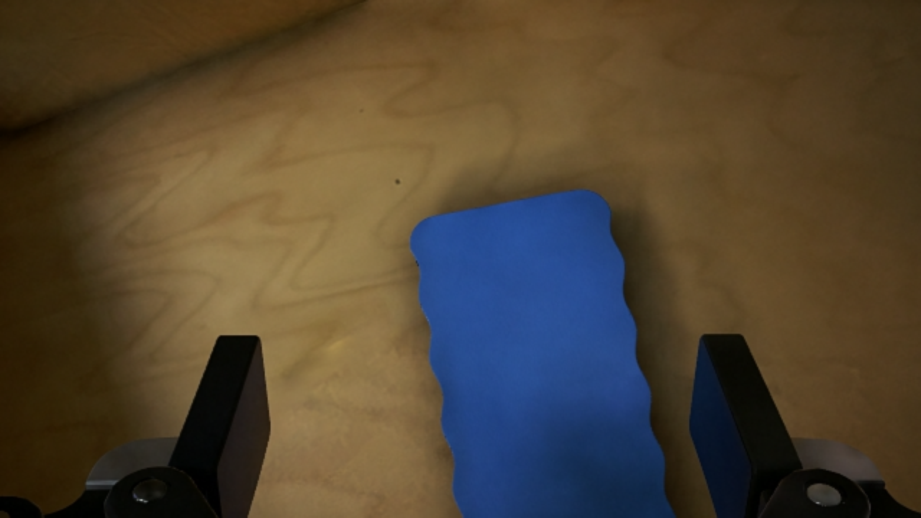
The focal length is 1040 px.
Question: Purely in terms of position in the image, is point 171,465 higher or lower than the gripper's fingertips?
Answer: Lower.

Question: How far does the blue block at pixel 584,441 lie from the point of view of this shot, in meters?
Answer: 0.254 m.

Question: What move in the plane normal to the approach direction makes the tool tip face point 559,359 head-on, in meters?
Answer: Right by 0.021 m, then down by 0.038 m.

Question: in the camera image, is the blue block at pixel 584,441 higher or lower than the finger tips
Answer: Lower.

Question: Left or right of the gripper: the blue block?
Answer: Right.

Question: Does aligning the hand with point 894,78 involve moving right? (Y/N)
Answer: Y.

